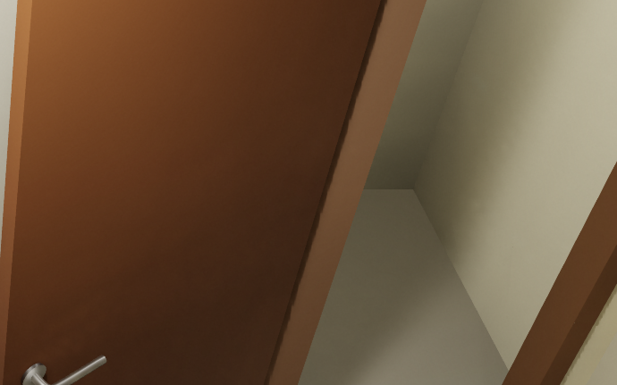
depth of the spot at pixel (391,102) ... 7 feet
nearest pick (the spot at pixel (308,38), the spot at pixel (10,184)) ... The spot at pixel (10,184)
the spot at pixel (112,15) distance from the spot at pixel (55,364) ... 2 feet
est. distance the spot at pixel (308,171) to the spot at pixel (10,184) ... 3 feet
